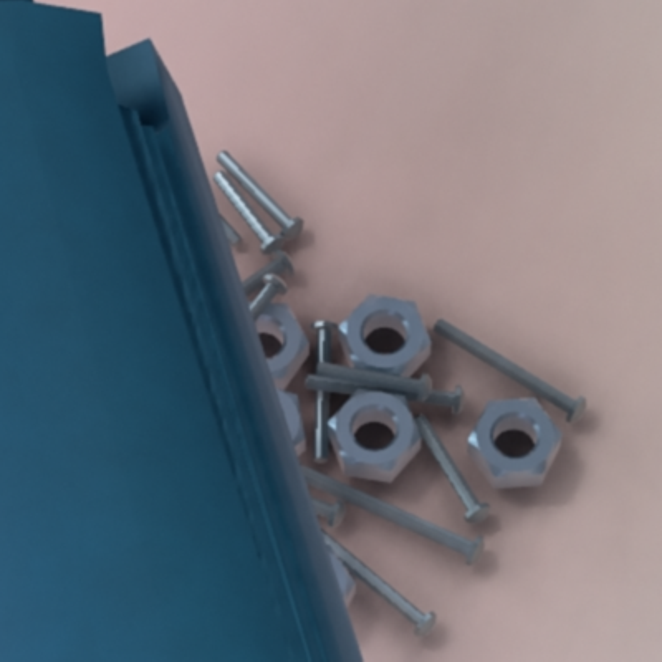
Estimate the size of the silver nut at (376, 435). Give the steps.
Actual span ~ 2.0 cm
Edge pixels: (328, 428), (420, 442)
Span in the image = sqrt((420 - 328)**2 + (442 - 428)**2) = 93 px
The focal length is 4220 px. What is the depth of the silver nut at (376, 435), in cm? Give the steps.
Depth = focal length * actual span / span in the image = 4220 * 2.0 / 93 = 90.8 cm
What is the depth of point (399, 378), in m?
0.920
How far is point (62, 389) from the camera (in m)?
0.395
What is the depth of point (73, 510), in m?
0.389
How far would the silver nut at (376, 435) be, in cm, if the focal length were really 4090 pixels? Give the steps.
Depth = focal length * actual span / span in the image = 4090 * 2.0 / 93 = 88.0 cm
